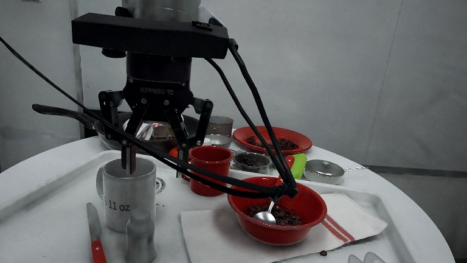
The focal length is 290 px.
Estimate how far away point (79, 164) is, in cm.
61.7
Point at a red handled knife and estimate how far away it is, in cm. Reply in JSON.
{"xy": [96, 231], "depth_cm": 44.7}
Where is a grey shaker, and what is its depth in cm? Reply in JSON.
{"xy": [139, 250], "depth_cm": 38.7}
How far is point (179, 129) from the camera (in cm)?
35.1
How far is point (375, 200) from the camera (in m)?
0.596
